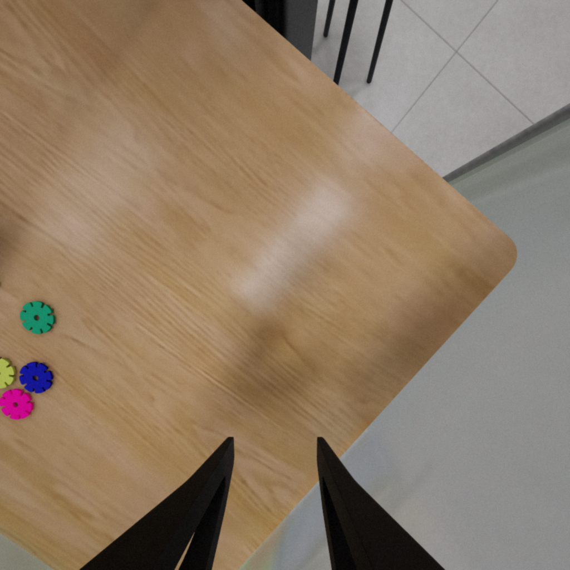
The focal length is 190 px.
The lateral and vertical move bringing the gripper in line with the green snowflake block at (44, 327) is twenty-three centimetres to the left and four centimetres up.
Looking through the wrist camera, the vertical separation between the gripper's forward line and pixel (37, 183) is seventeen centimetres up.
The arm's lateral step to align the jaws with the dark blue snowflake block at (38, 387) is twenty-five centimetres to the left.
